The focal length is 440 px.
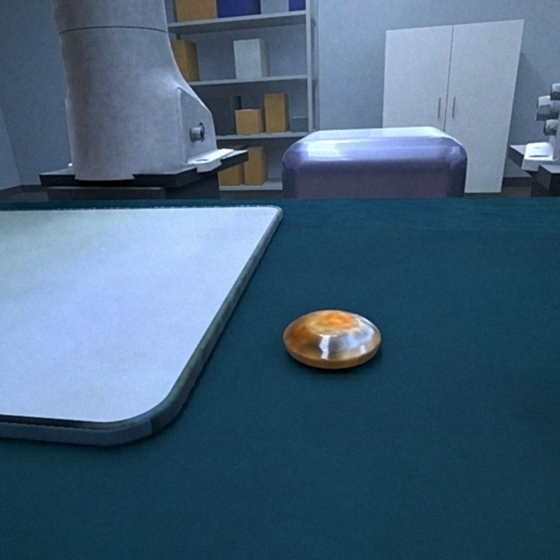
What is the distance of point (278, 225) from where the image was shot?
0.282 m

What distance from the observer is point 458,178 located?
479 mm

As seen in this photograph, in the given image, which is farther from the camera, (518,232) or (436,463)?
(518,232)

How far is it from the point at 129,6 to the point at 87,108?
0.341 ft

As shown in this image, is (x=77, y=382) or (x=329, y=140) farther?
(x=329, y=140)

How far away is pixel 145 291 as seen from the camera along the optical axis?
0.177m

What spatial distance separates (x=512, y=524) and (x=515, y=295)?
0.108 meters

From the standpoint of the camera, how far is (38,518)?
0.087 metres

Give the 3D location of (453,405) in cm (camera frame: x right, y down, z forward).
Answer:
(4.4, 3.2, 11.2)

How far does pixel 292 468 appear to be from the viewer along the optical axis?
95 millimetres

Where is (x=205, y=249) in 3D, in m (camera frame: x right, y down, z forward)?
(-0.038, -0.015, 0.224)

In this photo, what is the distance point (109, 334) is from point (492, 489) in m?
0.115

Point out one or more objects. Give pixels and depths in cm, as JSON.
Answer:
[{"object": "glossy amber-brown disc", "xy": [345, 342], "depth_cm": 12.7}, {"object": "white board", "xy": [114, 341], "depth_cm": 14.0}]

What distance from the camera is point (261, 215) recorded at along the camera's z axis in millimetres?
287

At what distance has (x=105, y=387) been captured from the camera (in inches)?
4.61

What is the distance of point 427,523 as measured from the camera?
0.082 metres

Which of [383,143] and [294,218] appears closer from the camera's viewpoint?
[294,218]

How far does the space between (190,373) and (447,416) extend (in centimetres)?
6.7
